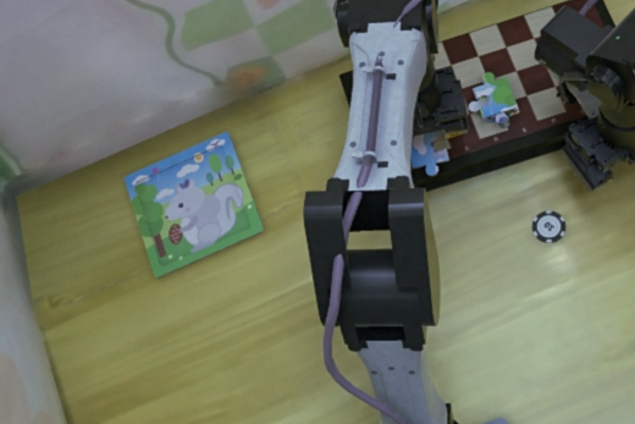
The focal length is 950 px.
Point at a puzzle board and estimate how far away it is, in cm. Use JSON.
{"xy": [188, 191], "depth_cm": 122.5}
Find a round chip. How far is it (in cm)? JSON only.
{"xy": [552, 225], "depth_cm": 112.8}
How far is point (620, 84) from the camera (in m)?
0.847
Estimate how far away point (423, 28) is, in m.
0.822
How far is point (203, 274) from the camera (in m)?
1.183
